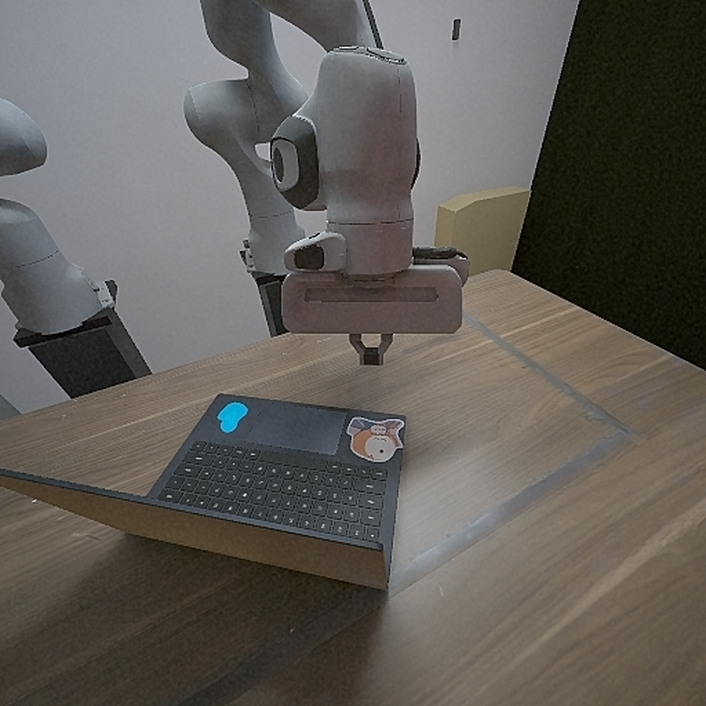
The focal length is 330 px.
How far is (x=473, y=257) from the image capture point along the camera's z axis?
1770 millimetres

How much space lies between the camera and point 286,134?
320 millimetres

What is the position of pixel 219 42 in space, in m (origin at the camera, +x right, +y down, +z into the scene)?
(-0.223, -0.520, 0.558)

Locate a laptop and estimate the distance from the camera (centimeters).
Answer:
(235, 498), 39.8 centimeters

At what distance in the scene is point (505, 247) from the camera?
6.050 ft

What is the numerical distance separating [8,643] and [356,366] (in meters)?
0.493

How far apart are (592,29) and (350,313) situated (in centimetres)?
196.9

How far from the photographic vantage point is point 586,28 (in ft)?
4.696

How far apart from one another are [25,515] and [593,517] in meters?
0.667

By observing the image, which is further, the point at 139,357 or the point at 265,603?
the point at 139,357

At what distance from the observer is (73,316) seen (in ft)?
2.307

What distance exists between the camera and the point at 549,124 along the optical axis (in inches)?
66.28

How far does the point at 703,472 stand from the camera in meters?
0.401

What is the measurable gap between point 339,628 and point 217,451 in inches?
10.02

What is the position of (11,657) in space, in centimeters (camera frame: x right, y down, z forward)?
(-31.0, 27.6, 30.3)

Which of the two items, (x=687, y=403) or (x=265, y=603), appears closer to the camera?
(x=265, y=603)

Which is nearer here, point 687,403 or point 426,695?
point 426,695

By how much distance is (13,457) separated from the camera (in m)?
0.475
